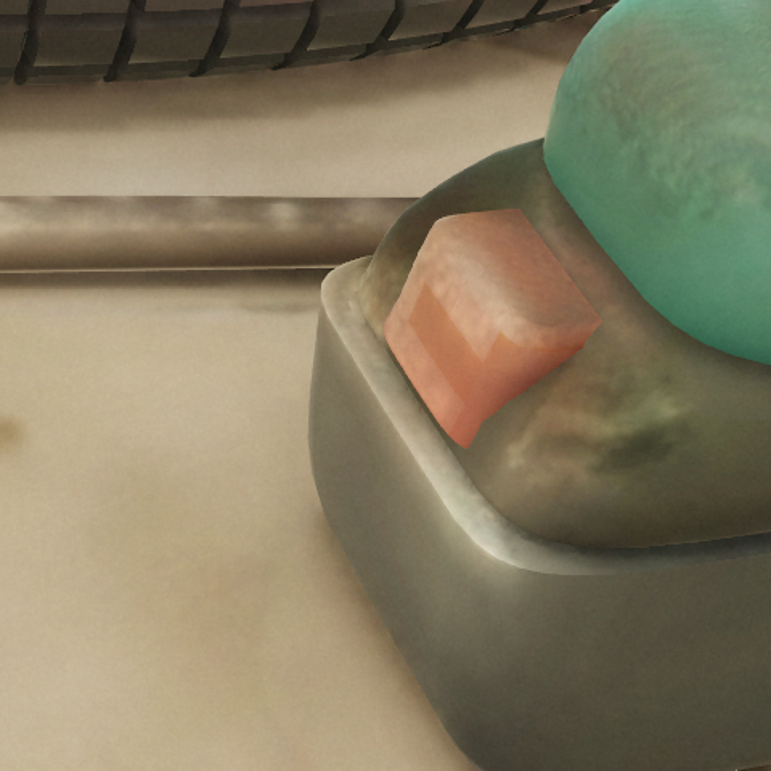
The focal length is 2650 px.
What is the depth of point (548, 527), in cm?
31.2
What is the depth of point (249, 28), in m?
0.450
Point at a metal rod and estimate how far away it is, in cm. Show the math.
Position in the image: (60, 238)
Edges: (133, 196), (133, 271)
Apparent span = 271 − 196 = 75 px
True span ≈ 1.2 cm
Distance = focal length × true span ÷ apparent span = 2650 × 1.2 ÷ 75 = 42.4 cm
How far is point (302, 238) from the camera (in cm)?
42.3
